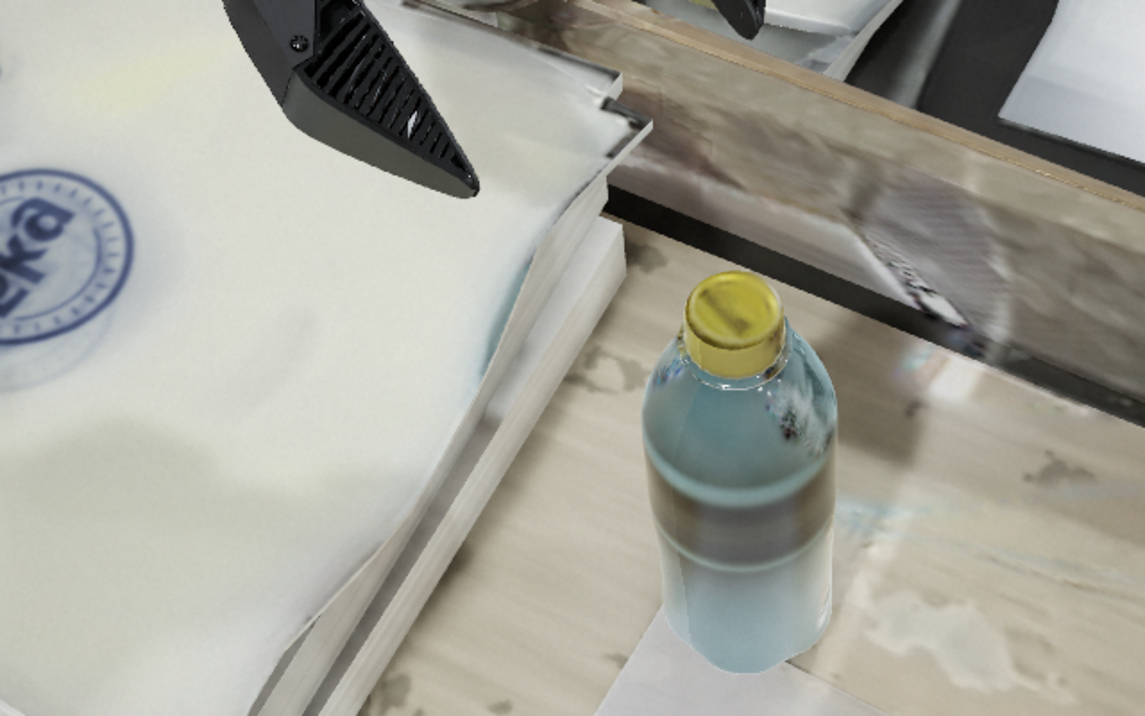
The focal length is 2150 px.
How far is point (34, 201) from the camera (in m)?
0.733
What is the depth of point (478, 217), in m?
0.707
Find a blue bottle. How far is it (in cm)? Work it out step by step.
Location: (750, 545)
Edges: (649, 503), (837, 490)
Apparent size = √((837 − 649)² + (503 − 490)²) = 188 px
Actual size ≈ 5.7 cm
Distance = focal length × actual size / apparent size = 2150 × 5.7 / 188 = 65.2 cm
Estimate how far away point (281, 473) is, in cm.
67.0
